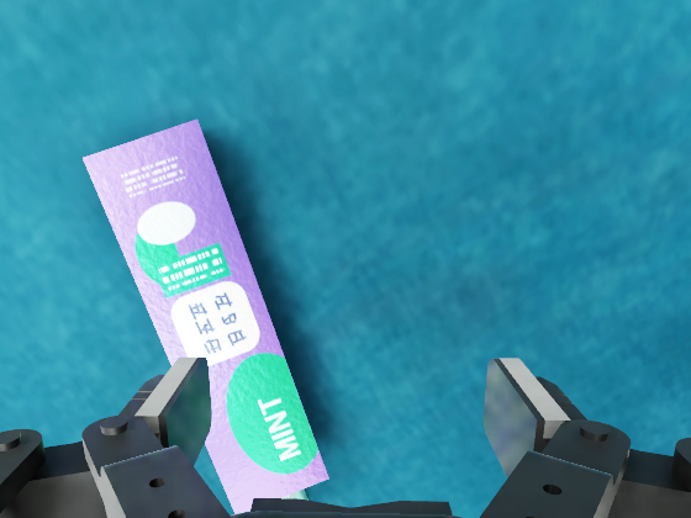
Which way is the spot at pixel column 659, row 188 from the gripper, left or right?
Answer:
Right
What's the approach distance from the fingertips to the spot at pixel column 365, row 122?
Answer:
5.9 in
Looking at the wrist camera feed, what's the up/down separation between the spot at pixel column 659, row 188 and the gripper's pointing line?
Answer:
1.7 in up
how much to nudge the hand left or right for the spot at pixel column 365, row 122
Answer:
0.4 in to the right
